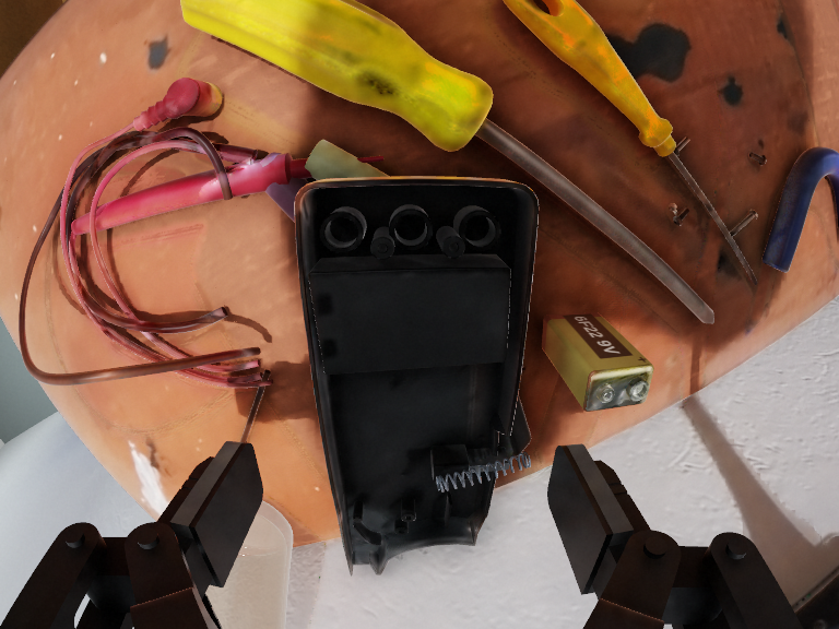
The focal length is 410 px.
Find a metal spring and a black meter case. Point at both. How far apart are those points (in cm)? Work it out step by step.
Metal spring: pixel (439, 479), depth: about 14.5 cm
Black meter case: pixel (411, 395), depth: about 15.0 cm
Gap in the image plane: about 3.4 cm
Depth gap = 15.0 - 14.5 = 0.5 cm
Total distance = sqrt(gap in the image plane^2 + depth gap^2) = sqrt(3.4^2 + 0.5^2) = 3.4 cm
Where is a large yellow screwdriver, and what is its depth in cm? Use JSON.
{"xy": [365, 51], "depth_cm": 9.3}
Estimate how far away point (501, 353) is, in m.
0.125
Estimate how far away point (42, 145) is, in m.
0.113
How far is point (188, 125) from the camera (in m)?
0.120
